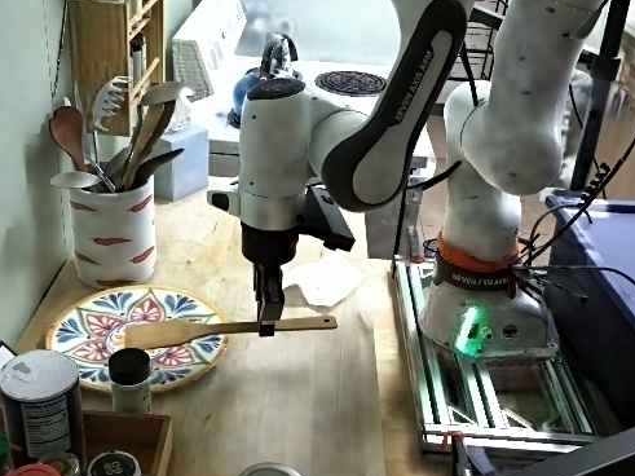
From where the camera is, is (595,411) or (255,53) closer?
(595,411)

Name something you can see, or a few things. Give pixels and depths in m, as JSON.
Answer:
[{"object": "wooden utensil", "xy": [192, 330], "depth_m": 1.033}]

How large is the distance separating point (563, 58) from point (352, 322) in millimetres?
502

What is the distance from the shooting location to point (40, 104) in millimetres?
1118

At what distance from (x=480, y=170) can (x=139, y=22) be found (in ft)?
2.580

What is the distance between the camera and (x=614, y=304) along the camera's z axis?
112.7 cm

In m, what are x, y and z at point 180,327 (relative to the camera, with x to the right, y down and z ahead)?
(-0.193, 0.127, 1.038)

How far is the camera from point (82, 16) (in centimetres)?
120.4

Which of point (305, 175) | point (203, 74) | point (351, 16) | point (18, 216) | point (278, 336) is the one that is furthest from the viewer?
point (351, 16)

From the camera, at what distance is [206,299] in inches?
47.95

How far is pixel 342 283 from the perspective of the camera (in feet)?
4.182

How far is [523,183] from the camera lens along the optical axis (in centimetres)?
97.0

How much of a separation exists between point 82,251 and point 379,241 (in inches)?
37.14

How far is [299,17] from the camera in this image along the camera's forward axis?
2502mm

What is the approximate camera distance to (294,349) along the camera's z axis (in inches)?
44.05

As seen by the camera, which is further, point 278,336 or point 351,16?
point 351,16

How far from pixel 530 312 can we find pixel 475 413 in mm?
187

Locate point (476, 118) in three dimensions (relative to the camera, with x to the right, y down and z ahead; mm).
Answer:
(218, -164, 1028)
